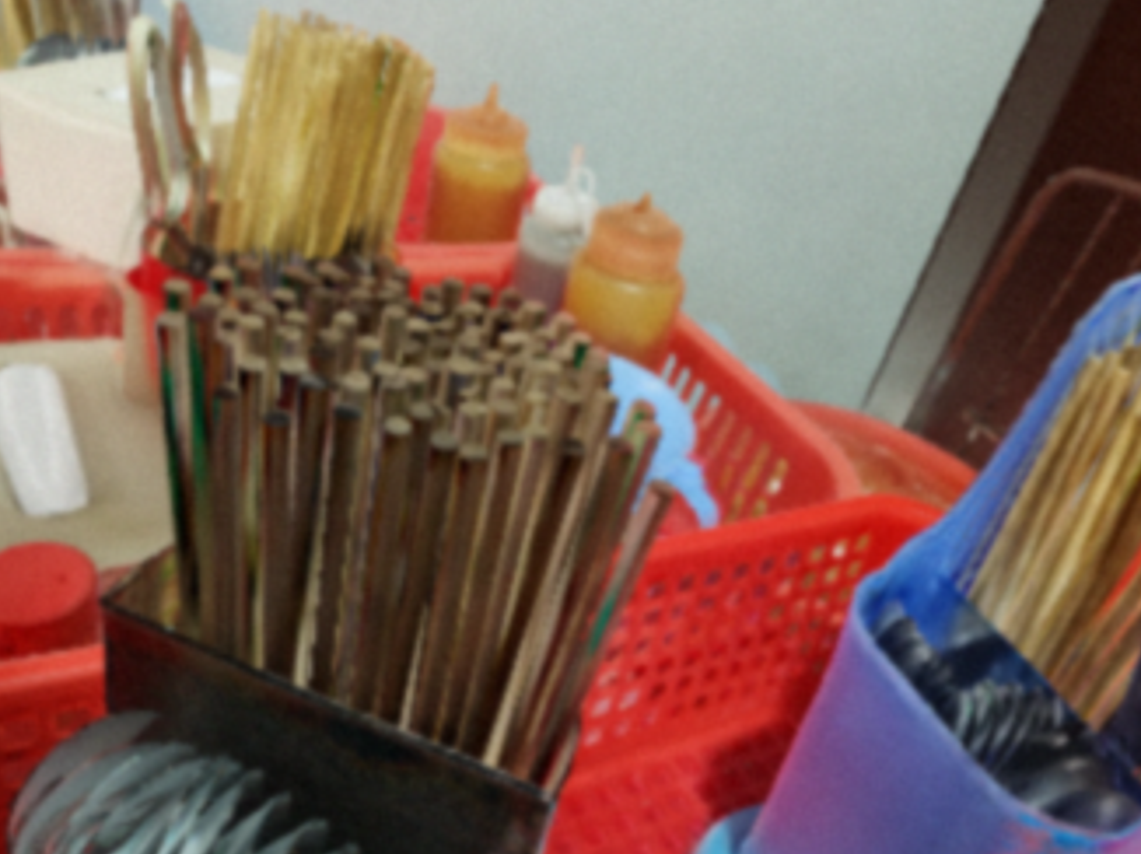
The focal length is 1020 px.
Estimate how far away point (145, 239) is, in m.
0.467
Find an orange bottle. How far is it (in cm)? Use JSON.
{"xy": [488, 215], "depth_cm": 70.0}
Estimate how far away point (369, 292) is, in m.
0.228
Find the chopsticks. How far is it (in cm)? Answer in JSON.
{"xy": [362, 159], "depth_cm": 50.8}
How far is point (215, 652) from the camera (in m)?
0.230
